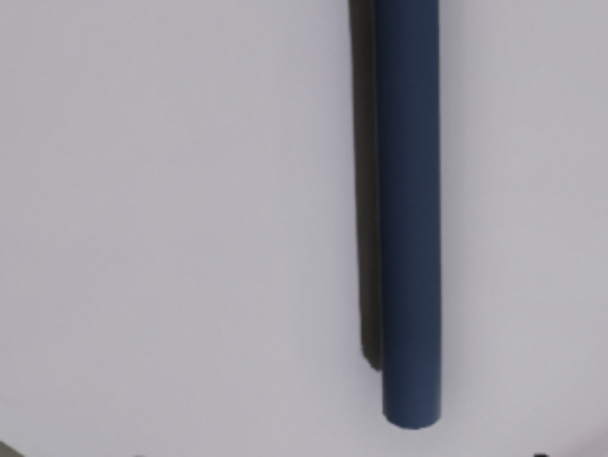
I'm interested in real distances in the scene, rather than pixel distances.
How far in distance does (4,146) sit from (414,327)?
0.062 meters

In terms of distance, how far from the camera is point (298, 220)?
159 mm

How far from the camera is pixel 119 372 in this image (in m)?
0.168

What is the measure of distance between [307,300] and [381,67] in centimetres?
3.9

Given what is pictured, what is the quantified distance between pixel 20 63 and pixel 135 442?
0.060m

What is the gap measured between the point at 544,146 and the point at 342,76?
30 millimetres

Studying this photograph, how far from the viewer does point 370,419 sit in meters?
0.172

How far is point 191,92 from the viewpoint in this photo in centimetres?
15.1

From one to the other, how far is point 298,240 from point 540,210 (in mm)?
35

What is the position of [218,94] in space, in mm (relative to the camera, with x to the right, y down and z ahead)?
(-12, -18, 151)

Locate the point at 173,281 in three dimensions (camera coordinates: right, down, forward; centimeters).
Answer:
(-1.9, 0.7, 16.2)

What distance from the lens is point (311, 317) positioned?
0.165m

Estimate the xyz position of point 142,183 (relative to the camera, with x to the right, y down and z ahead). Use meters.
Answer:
(-0.023, -0.006, 0.156)

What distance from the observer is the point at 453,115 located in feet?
0.501

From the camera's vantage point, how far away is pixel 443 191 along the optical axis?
157 millimetres

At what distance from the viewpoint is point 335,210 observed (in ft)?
0.519

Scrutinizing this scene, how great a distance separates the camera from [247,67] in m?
0.150
